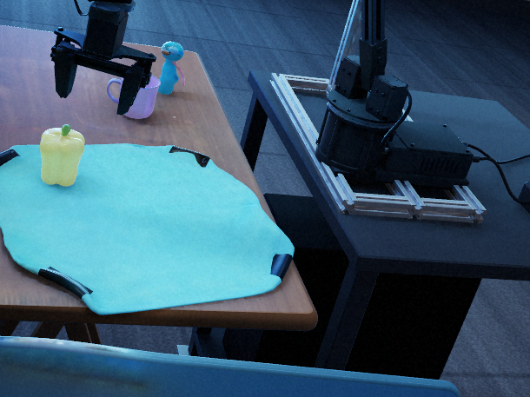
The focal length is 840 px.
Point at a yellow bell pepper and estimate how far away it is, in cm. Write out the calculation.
Position in the image: (56, 162)
Edges: (56, 183), (65, 124)
Span in pixels = sqrt((65 - 56)^2 + (183 - 124)^2) = 60 px
Physical span: about 6.4 cm
Depth = focal length * physical span / span in pixels = 840 * 6.4 / 60 = 89.6 cm
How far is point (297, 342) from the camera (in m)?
1.396
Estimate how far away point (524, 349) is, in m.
2.043
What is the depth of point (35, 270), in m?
0.743
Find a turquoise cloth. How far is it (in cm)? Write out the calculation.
Position in the image: (117, 223)
Edges: (1, 230), (277, 226)
Span in pixels = sqrt((277 - 1)^2 + (230 - 226)^2) = 276 px
Physical span: about 29.1 cm
Depth = focal length * physical span / span in pixels = 840 * 29.1 / 276 = 88.6 cm
